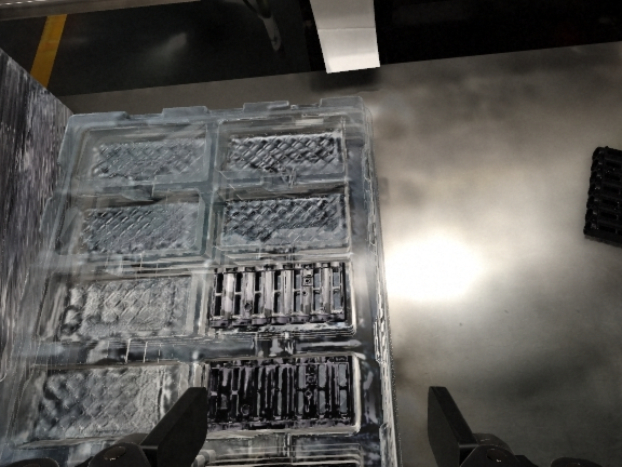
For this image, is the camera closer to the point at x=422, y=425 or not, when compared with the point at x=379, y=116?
Yes
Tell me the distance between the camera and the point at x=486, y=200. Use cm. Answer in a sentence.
That's 54 cm.
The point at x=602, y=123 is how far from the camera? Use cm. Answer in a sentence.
I'd estimate 56 cm.
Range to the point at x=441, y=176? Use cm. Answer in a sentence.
The camera is 56 cm from the point at x=441, y=176.
